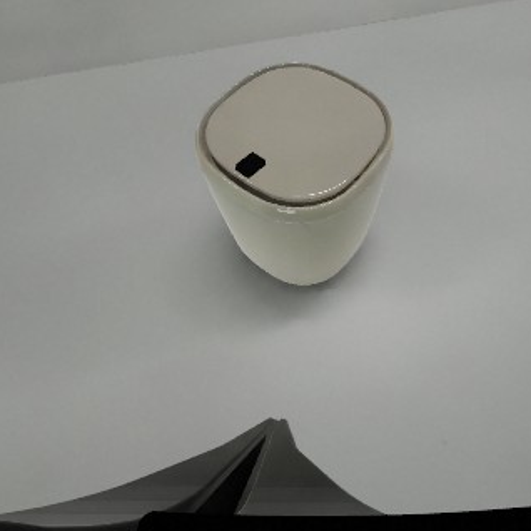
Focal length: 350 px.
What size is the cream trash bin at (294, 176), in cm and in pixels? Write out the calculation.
Real size: about 16.1 cm
Edge pixels: (244, 253), (335, 72)
Apparent size = sqrt((335 - 244)^2 + (253 - 72)^2) = 203 px
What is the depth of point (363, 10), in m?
0.536
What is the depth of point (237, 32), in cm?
51.3
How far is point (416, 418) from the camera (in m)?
0.290
